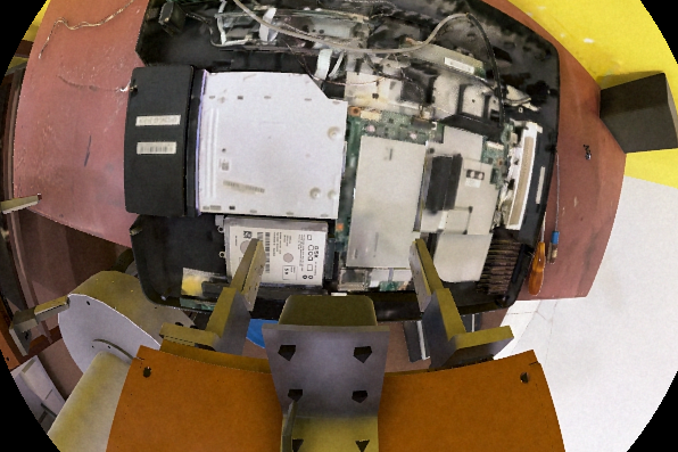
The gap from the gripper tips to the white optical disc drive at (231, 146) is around 13.6 centimetres.
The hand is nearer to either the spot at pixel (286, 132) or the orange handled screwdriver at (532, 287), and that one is the spot at pixel (286, 132).
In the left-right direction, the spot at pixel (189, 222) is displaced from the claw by 15.3 centimetres to the left.
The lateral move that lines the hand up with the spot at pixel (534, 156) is 22.8 centimetres to the right.
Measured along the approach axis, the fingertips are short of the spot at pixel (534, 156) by 12.6 centimetres.
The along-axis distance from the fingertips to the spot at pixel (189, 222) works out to 7.3 centimetres.
